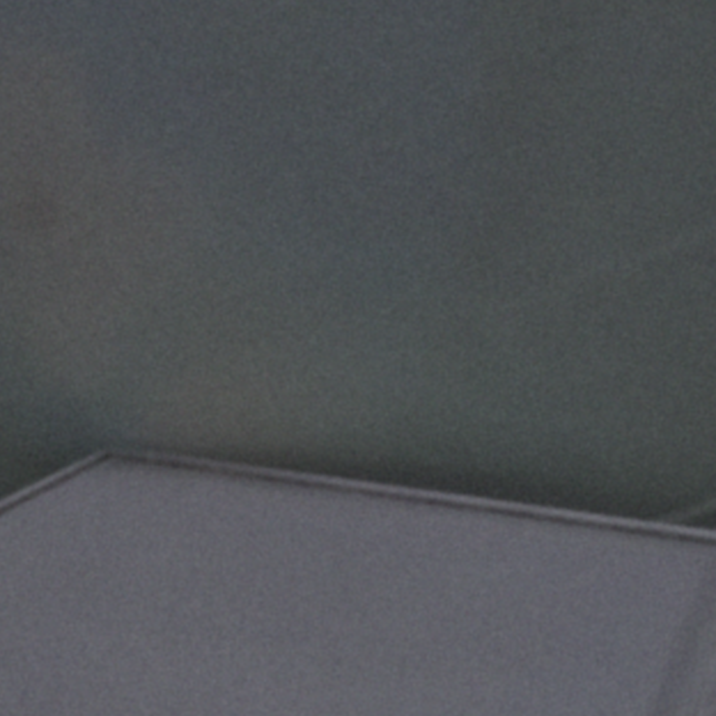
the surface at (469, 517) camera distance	30 cm
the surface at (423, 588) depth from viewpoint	26 cm
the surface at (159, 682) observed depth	22 cm
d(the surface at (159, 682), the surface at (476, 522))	10 cm
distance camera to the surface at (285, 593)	26 cm
